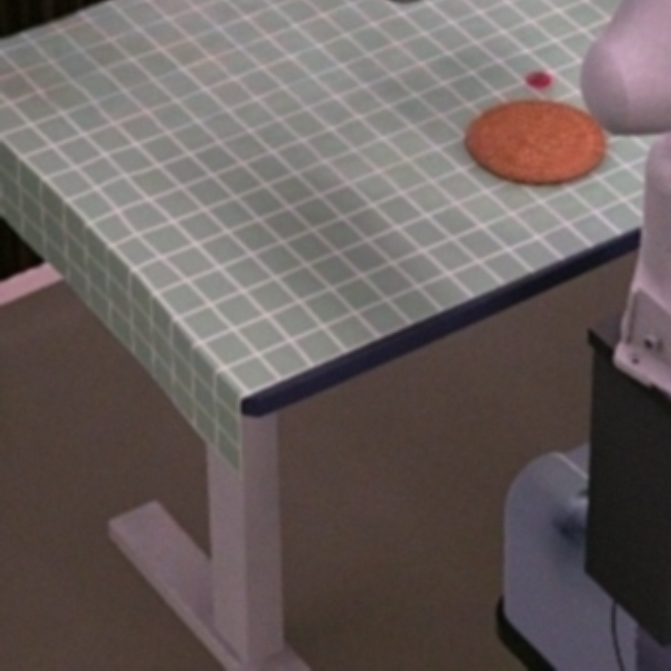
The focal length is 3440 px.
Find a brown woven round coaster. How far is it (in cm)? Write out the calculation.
Position in the image: (513, 129)
Endpoints: (465, 142), (607, 142)
Size in the image = 607 - 465 = 142 px
True size ≈ 15.5 cm
Distance = focal length · true size / size in the image = 3440 · 15.5 / 142 = 375.5 cm
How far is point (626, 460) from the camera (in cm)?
353.5
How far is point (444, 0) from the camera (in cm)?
398.8
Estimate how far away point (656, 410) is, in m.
3.451
